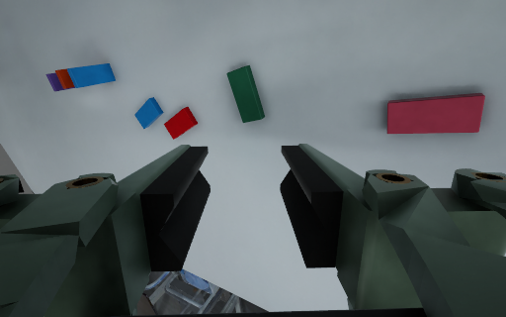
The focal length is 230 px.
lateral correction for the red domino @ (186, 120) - Left.
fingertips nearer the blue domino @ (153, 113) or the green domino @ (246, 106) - The green domino.
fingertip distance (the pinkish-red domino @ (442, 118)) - 12 cm.
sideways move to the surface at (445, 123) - 12 cm right.
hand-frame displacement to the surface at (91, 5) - 17 cm left, 12 cm up, 19 cm forward.
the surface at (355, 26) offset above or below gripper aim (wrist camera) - 7 cm up.
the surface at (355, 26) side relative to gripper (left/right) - Right.
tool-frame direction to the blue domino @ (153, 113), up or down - Up.
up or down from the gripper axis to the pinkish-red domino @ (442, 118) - Up.
